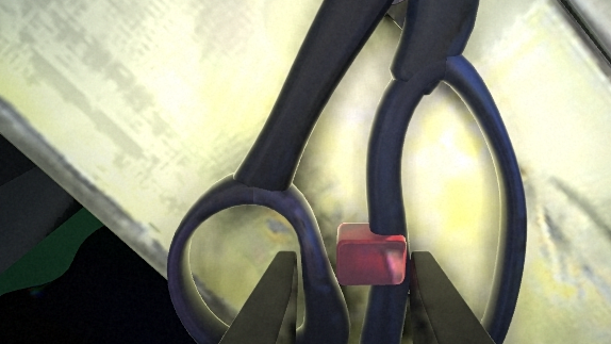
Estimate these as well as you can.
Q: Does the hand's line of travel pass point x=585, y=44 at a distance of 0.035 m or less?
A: No
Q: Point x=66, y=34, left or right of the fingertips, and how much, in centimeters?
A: left by 6.3
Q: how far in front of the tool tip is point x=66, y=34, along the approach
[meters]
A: 0.031
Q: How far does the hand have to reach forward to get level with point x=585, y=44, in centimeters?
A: 2.9
